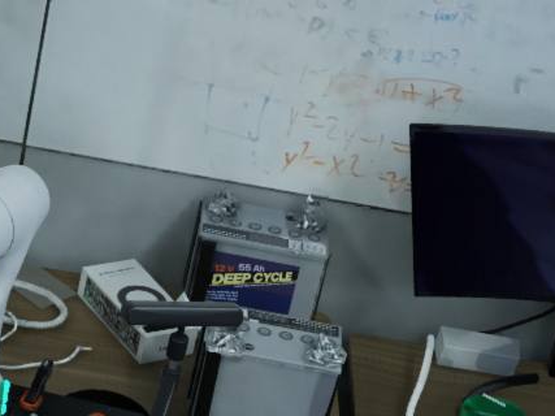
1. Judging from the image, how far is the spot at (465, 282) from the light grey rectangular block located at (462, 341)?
about 0.6 feet
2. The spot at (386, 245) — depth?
about 13.6 feet
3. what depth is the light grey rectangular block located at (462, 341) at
about 13.5 feet
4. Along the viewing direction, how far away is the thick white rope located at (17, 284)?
about 13.3 feet
